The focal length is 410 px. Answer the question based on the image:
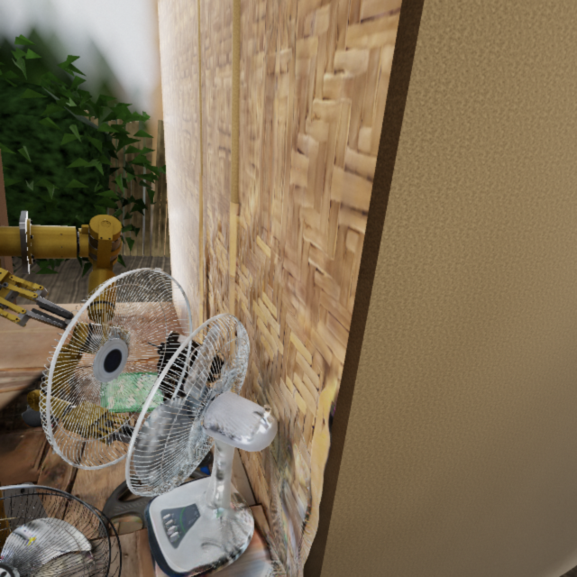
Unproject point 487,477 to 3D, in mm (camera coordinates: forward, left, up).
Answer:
(1191, -577, -548)

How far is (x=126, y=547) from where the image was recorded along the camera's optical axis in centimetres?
109.4

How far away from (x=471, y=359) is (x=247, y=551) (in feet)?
2.64

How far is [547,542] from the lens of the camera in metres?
1.77

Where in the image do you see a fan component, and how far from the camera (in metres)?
(37, 531), 1.032 metres

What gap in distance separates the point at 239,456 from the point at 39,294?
3.220 feet

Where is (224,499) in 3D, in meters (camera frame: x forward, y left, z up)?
(1.133, 0.175, -0.581)

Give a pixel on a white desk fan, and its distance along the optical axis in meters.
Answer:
(187, 526), 1.108 meters

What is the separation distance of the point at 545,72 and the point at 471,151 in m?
0.17

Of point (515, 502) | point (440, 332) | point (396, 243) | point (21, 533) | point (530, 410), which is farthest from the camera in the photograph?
point (515, 502)

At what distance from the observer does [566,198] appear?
80.3cm

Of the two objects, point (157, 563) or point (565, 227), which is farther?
point (157, 563)

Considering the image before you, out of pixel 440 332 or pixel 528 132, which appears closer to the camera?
pixel 528 132

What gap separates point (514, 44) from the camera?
59.2 centimetres

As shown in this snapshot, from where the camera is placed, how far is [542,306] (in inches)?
36.64

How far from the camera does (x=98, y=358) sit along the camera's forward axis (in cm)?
98.3

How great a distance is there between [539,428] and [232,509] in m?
0.93

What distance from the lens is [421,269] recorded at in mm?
700

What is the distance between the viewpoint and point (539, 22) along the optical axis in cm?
59.6
